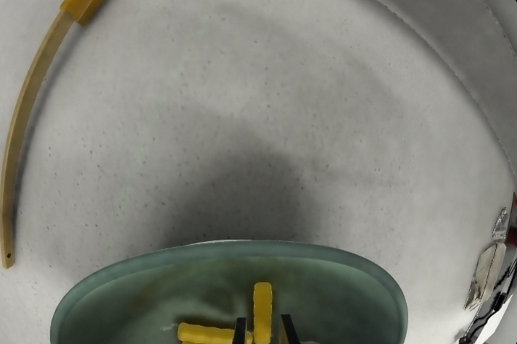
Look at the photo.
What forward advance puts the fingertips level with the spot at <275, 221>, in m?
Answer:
0.024 meters or so.
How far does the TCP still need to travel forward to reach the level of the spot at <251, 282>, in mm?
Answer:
About 12 millimeters.
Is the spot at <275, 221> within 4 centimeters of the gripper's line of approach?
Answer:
No
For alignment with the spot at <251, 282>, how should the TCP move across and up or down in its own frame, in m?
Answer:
Move 0.008 meters left and 0.028 meters up.
